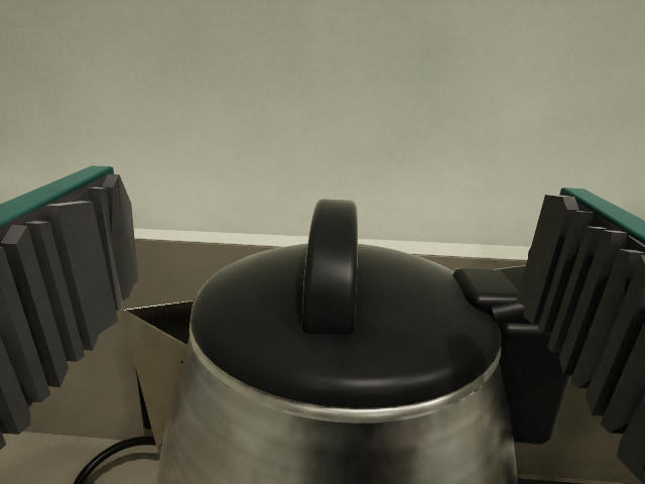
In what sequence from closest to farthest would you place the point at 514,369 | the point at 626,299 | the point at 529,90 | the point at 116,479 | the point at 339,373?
the point at 626,299 < the point at 339,373 < the point at 514,369 < the point at 529,90 < the point at 116,479

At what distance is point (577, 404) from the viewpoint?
0.31m

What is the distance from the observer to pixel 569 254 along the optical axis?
0.07 meters

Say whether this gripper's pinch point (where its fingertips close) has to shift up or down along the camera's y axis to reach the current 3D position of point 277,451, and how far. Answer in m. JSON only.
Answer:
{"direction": "down", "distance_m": 0.049}

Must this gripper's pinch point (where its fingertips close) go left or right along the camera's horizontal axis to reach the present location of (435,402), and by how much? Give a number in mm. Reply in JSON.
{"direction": "right", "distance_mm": 24}

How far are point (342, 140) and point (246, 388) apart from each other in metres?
0.22

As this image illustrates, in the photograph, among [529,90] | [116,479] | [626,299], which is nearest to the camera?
[626,299]

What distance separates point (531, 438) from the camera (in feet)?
0.42

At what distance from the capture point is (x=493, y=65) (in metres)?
0.26

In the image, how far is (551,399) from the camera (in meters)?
0.12

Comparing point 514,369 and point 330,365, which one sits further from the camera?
point 514,369

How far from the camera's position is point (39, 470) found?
1.070 ft

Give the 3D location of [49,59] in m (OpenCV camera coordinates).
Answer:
(-0.182, -0.121, 0.277)

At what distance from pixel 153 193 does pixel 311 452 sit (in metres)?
0.26

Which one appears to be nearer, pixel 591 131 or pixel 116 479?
pixel 591 131

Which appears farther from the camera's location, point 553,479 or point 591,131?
point 553,479

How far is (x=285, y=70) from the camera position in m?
0.27

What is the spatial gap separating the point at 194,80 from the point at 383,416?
256 millimetres

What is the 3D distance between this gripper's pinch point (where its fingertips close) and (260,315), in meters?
0.04

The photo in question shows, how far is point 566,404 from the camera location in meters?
0.31

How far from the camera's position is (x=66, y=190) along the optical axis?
0.07 metres

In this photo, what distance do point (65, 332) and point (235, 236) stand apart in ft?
0.80

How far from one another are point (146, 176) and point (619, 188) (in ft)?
1.09

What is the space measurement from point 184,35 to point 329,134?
112mm

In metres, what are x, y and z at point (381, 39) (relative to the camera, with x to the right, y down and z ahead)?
(0.037, -0.128, 0.263)

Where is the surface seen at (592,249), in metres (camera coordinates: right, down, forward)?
(0.040, 0.001, 0.062)

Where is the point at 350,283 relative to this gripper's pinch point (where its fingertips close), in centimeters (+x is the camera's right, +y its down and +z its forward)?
(0.5, 1.1, 1.9)
